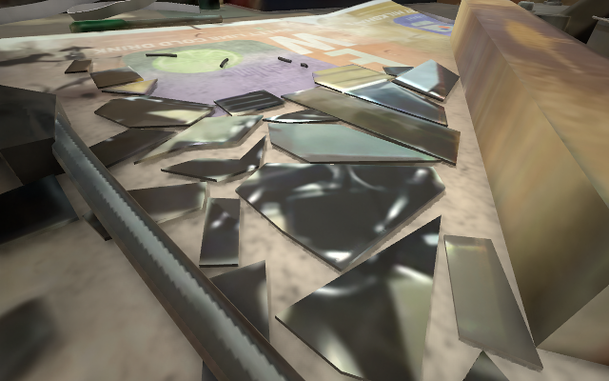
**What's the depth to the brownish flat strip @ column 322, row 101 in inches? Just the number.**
5.7

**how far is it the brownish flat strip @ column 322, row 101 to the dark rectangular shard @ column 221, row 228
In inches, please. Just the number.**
3.7

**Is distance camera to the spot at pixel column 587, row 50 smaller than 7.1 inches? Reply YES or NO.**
YES.

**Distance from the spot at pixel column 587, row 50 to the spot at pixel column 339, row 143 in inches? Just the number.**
4.5

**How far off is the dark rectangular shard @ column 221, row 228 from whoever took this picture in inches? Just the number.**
3.0

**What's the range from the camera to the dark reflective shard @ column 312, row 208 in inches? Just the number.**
3.2

